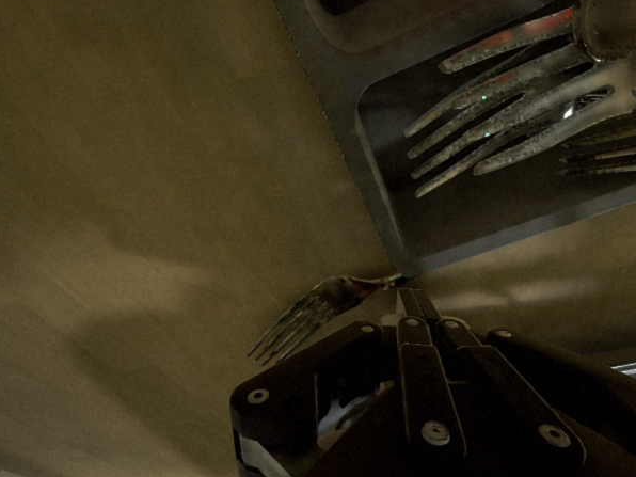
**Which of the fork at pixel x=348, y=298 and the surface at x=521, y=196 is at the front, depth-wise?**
The surface at x=521, y=196

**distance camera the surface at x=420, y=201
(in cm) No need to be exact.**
11 cm

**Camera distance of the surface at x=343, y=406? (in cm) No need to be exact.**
11 cm

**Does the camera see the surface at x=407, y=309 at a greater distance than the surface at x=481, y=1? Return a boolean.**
True

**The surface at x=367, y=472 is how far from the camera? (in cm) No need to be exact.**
6 cm

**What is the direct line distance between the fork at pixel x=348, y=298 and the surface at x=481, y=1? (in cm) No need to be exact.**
13 cm

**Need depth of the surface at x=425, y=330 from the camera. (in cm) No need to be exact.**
11 cm

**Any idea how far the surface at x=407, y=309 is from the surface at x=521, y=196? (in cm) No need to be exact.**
7 cm

